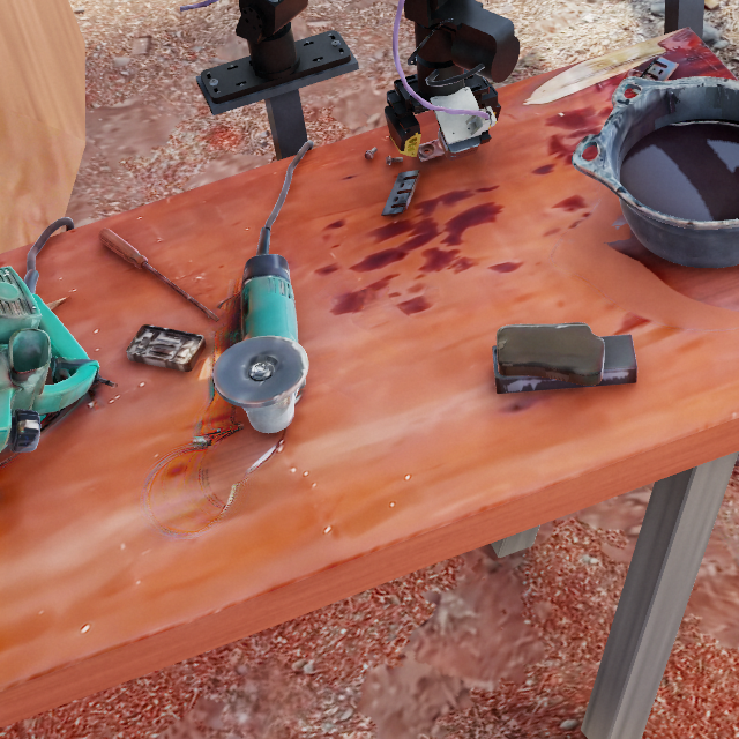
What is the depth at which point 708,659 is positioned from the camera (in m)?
2.258

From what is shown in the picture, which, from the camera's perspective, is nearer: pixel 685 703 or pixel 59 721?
pixel 685 703

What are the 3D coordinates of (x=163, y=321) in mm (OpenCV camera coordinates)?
(-243, -56, 1796)

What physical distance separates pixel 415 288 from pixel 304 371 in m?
0.247

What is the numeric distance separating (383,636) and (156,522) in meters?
0.867

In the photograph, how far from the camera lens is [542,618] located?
2.369 meters

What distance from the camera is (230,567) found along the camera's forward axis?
154.3cm

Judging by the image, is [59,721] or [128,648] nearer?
[128,648]

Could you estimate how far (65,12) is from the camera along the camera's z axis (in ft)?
9.716

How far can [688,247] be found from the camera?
1.714 metres

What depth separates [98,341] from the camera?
5.859 ft

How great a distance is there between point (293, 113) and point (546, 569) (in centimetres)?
84.0

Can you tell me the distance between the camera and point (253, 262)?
5.812 feet

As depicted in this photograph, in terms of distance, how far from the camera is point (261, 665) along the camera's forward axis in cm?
237.4

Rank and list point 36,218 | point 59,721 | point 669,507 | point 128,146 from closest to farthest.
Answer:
point 669,507, point 59,721, point 36,218, point 128,146

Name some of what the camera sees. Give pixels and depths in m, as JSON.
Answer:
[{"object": "green angle grinder", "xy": [258, 372], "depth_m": 1.603}, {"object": "grinder cord", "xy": [282, 195], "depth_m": 1.876}, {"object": "sharpening stone", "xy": [544, 355], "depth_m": 1.626}, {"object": "small rectangular block", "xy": [180, 344], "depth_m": 1.752}, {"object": "slotted metal plate", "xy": [397, 188], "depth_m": 1.900}, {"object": "round tub", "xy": [658, 156], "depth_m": 1.796}]

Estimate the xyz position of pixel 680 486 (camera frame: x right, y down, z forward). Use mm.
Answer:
(373, 140, 1828)

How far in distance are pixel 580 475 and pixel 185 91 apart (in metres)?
2.044
